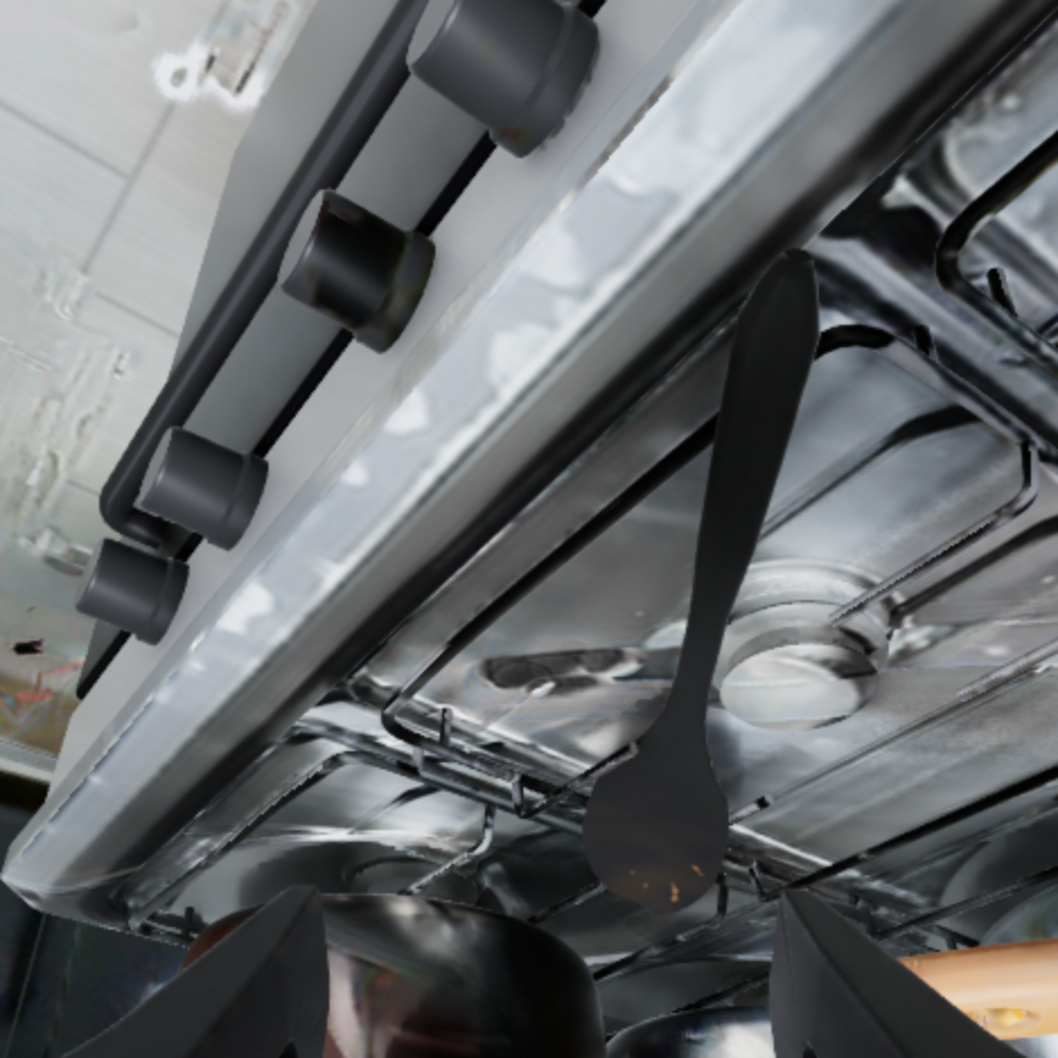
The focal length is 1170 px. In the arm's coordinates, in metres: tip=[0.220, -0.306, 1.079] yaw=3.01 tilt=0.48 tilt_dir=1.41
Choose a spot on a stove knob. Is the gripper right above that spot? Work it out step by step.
Stove knob: at (463, 53)
Spot straight below the gripper: above the image
Error right in the image ≈ -0.027 m
Error up in the image ≈ -0.048 m
Image right, in the arm's axes = (cos(yaw), sin(yaw)) = (cos(3.01), sin(3.01)) = (-0.991, 0.131)
Image up, in the arm's axes = (-sin(yaw), cos(yaw)) = (-0.131, -0.991)
Move = error right × image right + error up × image up = -0.027 × (-0.991, 0.131) + (-0.048) × (-0.131, -0.991) = (0.033, 0.044) m
New position = tip + move = (0.220, -0.306) + (0.033, 0.044) = (0.253, -0.262) m
Length of the move = √(0.033² + 0.044²) = 0.055 m
Lined up (within 0.02 m)? 0.055 ≥ 0.02, so no
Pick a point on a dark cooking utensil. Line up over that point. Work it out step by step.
Dark cooking utensil: at (655, 840)
Spot straight below the gripper: above the image
Error right in the image ≈ 0.038 m
Error up in the image ≈ -0.297 m
Image right, in the arm's axes = (cos(yaw), sin(yaw)) = (cos(3.01), sin(3.01)) = (-0.991, 0.131)
Image up, in the arm's axes = (-sin(yaw), cos(yaw)) = (-0.131, -0.991)
Move = error right × image right + error up × image up = 0.038 × (-0.991, 0.131) + (-0.297) × (-0.131, -0.991) = (0.001, 0.299) m
New position = tip + move = (0.220, -0.306) + (0.001, 0.299) = (0.221, -0.007) m
Length of the move = √(0.001² + 0.299²) = 0.299 m
Lined up before the move (within 0.02 m)? 0.299 ≥ 0.02, so no
